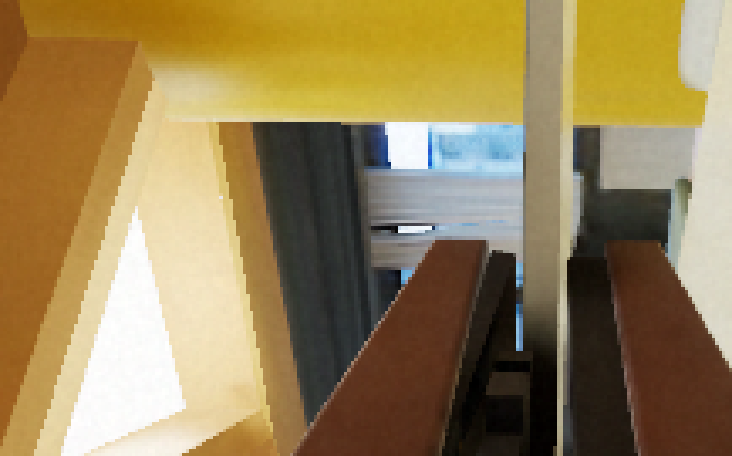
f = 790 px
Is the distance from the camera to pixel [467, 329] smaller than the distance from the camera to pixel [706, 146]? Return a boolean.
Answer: True
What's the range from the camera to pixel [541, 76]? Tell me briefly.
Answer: From the lens, pixel [541, 76] is about 5.0 cm away.
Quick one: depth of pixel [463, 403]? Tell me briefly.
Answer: The camera depth at pixel [463, 403] is 4.1 cm.
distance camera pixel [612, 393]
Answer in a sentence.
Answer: Seen from the camera, pixel [612, 393] lies at a depth of 4.0 cm.
